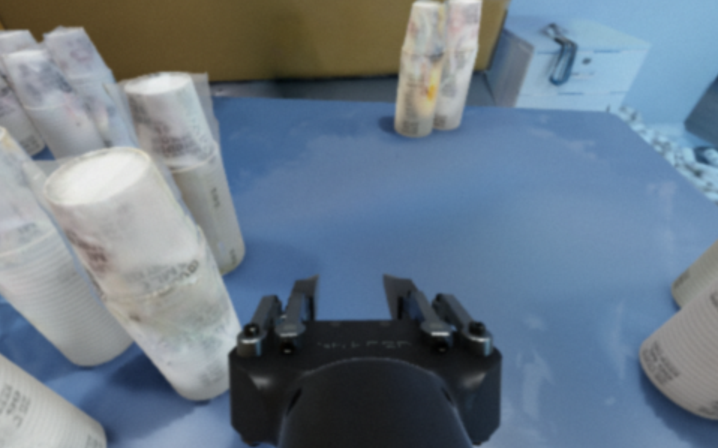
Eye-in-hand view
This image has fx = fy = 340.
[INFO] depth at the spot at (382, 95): 129.9 centimetres
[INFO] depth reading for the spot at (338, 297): 30.0 centimetres
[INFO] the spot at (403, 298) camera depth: 17.1 centimetres
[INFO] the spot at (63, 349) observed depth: 22.9 centimetres
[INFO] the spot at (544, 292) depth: 31.4 centimetres
